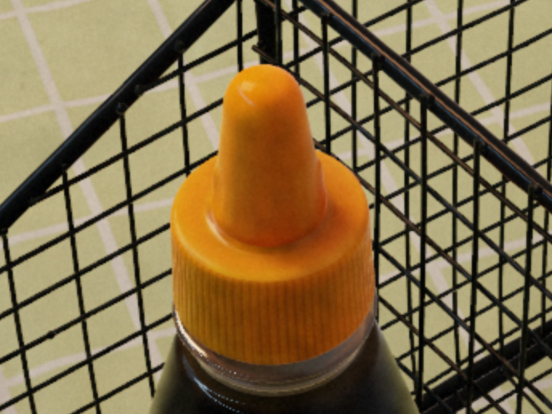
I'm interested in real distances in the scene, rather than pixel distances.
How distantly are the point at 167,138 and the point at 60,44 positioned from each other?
52 millimetres

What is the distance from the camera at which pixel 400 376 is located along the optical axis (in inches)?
14.04

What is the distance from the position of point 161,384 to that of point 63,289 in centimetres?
22.8

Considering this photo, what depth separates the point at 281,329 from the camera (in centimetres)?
32.2

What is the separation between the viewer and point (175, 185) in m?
0.61

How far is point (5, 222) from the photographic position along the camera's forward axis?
1.216 ft

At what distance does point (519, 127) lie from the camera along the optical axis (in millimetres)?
618

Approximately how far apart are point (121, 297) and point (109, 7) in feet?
0.88

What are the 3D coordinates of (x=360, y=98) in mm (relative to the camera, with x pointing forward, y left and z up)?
(630, -24, 31)

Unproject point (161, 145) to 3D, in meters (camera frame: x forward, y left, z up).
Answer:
(0.619, 0.033, 0.018)

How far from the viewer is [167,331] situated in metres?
0.56

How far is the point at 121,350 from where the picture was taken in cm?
56.1

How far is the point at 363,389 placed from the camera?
0.34 metres

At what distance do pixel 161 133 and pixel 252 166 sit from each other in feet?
0.24

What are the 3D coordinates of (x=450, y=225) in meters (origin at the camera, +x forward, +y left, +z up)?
(0.591, -0.047, -0.005)

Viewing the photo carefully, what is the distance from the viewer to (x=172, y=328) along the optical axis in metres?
0.57

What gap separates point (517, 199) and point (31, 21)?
16.2cm
